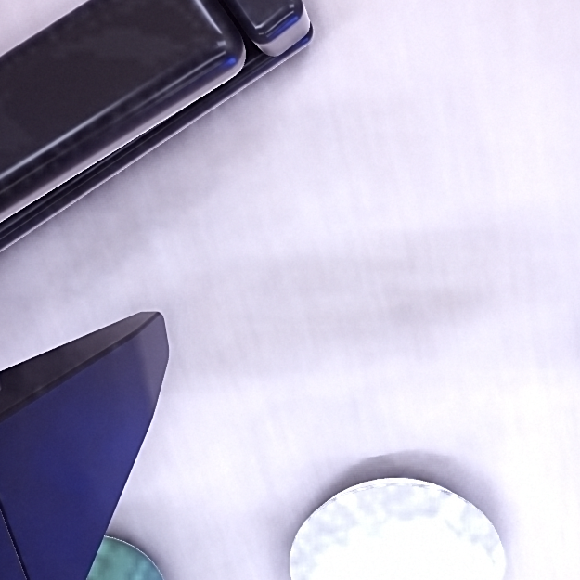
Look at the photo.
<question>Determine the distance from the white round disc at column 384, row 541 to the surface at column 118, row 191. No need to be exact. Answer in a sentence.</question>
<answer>distance from the white round disc at column 384, row 541 to the surface at column 118, row 191 is roughly 0.11 meters</answer>
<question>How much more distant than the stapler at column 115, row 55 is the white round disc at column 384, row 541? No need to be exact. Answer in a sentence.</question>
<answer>Relative to the camera, the white round disc at column 384, row 541 is deeper than the stapler at column 115, row 55 by 0.03 meters.</answer>
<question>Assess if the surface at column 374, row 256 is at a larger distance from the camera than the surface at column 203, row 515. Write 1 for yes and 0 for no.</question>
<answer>0</answer>
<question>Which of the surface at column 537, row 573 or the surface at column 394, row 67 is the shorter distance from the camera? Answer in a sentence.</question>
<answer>In the comparison between the surface at column 537, row 573 and the surface at column 394, row 67, the closer to the camera is the surface at column 394, row 67.</answer>
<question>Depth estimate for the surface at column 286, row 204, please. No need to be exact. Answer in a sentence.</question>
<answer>From the lens, the surface at column 286, row 204 is about 0.13 meters away.</answer>
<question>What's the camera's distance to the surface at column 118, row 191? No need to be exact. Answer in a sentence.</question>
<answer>In this image, the depth of the surface at column 118, row 191 is roughly 0.14 meters.</answer>
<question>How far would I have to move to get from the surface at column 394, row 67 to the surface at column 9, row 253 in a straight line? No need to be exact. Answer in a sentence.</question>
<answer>Going straight from the surface at column 394, row 67 to the surface at column 9, row 253 covers 0.10 meters.</answer>
